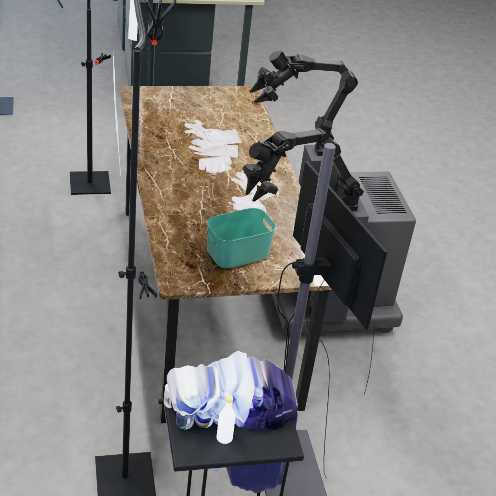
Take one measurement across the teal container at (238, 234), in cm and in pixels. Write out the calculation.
True size ≈ 21.3 cm
Edges: (235, 211), (247, 263)
Size in pixels = sqrt((247 - 235)^2 + (263 - 211)^2) = 53 px
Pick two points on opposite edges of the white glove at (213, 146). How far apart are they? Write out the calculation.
True size ≈ 19.9 cm
Edges: (194, 144), (237, 150)
Size in pixels = sqrt((237 - 194)^2 + (150 - 144)^2) = 43 px
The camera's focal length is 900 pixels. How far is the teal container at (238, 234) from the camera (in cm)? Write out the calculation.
Depth = focal length * true size / size in pixels = 900 * 21.3 / 53 = 361.7 cm
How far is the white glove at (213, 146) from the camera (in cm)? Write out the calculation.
Depth = focal length * true size / size in pixels = 900 * 19.9 / 43 = 416.5 cm
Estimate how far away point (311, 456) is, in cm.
368.5
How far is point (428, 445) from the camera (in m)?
3.808
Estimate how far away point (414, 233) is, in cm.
503.5
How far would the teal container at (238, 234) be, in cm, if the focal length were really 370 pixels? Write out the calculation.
Depth = focal length * true size / size in pixels = 370 * 21.3 / 53 = 148.7 cm
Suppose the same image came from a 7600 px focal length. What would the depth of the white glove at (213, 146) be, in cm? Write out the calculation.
Depth = focal length * true size / size in pixels = 7600 * 19.9 / 43 = 3517.2 cm
